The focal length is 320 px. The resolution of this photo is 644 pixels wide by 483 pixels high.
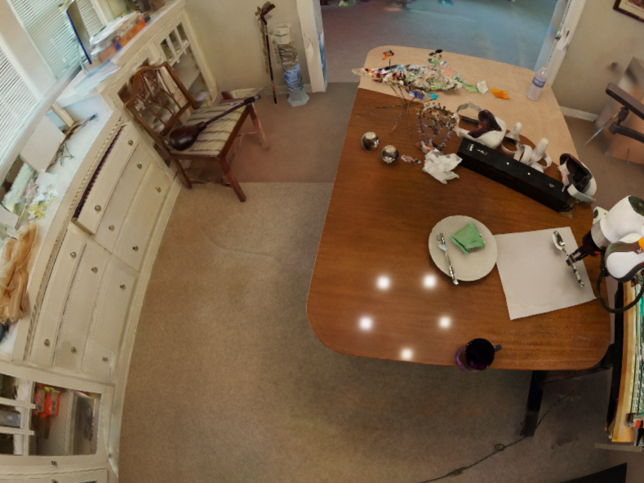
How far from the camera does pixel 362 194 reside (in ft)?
3.43

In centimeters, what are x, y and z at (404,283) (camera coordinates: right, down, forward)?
(23.5, 12.1, 88.8)

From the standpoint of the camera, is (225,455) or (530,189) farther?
(225,455)

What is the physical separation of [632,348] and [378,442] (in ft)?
3.97

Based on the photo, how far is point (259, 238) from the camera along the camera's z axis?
6.455 feet

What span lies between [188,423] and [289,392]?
0.64m

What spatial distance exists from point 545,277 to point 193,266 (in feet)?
6.24

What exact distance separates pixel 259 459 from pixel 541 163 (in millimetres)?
1920

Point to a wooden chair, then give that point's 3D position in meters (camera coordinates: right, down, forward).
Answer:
(214,135), at (-0.656, -0.632, 1.776)

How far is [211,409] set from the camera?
152.9 centimetres

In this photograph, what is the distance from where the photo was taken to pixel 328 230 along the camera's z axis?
1.00 m

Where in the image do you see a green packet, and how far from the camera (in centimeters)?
[464, 237], 89.4 centimeters

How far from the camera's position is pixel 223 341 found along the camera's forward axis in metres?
1.70

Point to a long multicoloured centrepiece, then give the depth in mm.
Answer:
[421, 78], 1207 mm

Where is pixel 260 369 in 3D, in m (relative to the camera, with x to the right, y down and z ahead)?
(-0.340, 0.679, 1.602)

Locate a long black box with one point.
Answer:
(523, 177)

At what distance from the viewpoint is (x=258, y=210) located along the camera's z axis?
206.8 cm

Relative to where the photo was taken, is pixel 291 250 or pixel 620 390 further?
pixel 291 250

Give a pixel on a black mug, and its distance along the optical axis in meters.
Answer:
[479, 351], 0.760 meters

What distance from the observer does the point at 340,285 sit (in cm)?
91.1

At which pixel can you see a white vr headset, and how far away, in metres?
(575, 178), 0.932 metres

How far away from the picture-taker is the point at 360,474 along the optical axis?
127.9 cm
